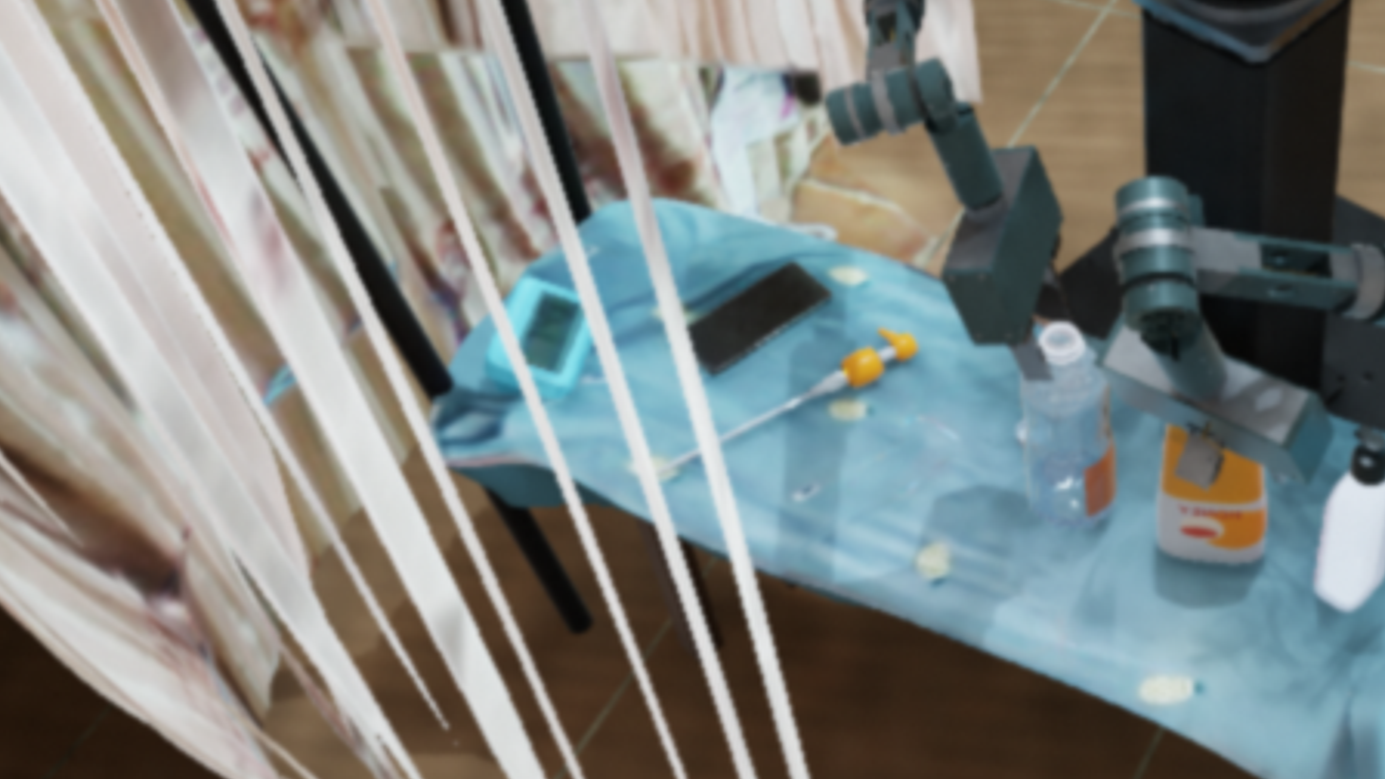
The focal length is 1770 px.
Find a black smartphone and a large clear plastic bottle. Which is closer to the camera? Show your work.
Black smartphone: pixel (758, 319), depth ≈ 193.0 cm
Large clear plastic bottle: pixel (1055, 406), depth ≈ 154.3 cm
Depths: 154.3 < 193.0
Answer: large clear plastic bottle
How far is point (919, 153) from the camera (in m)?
2.762
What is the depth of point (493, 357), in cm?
189.6
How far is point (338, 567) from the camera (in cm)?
238.7
